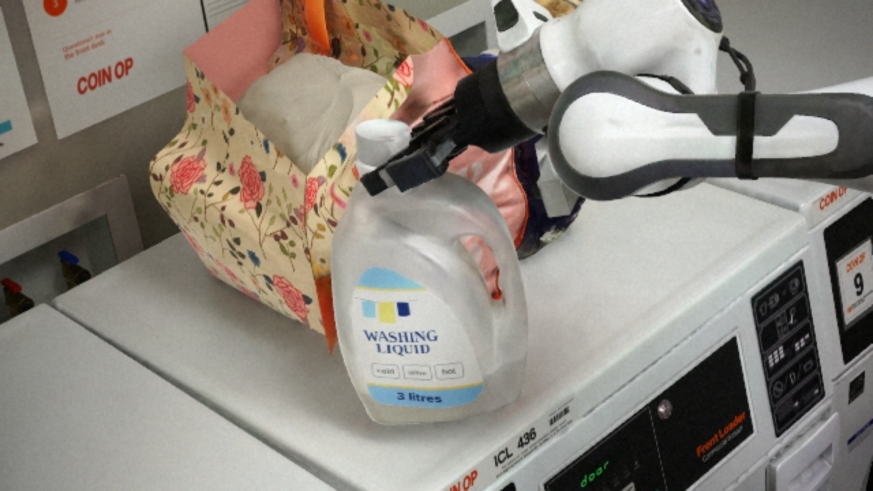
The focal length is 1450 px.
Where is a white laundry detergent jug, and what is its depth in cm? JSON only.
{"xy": [393, 333], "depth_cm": 138.9}
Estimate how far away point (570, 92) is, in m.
1.121
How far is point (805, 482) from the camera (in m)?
1.847
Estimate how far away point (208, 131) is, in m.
1.656
